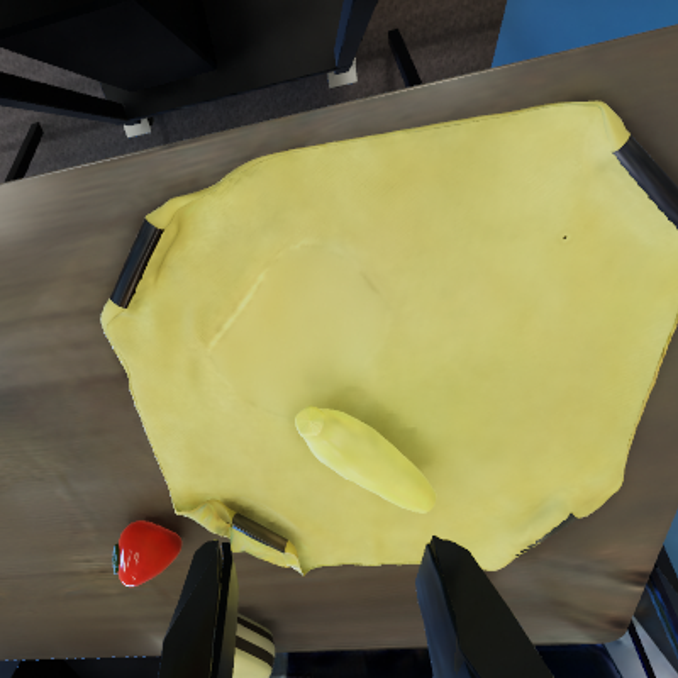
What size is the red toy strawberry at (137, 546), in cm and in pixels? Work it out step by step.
Real size ≈ 3.9 cm
Edges: (123, 532), (162, 570)
Size in pixels = √((162 - 123)² + (570 - 532)²) = 54 px
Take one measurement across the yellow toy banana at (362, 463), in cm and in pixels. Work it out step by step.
Real size ≈ 3.0 cm
Edges: (351, 481), (382, 435)
Size in pixels = √((382 - 351)² + (481 - 435)²) = 55 px
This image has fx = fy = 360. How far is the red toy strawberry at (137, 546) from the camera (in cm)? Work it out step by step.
Depth = focal length × real size / size in pixels = 360 × 3.9 / 54 = 26.0 cm
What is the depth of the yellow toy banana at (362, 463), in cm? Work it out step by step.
Depth = focal length × real size / size in pixels = 360 × 3.0 / 55 = 19.6 cm
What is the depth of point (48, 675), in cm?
43.5
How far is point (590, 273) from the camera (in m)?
0.173
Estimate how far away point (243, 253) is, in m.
0.178
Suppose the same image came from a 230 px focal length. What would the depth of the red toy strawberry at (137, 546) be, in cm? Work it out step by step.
Depth = focal length × real size / size in pixels = 230 × 3.9 / 54 = 16.6 cm
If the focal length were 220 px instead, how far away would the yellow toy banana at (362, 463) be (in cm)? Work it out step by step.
Depth = focal length × real size / size in pixels = 220 × 3.0 / 55 = 12.0 cm
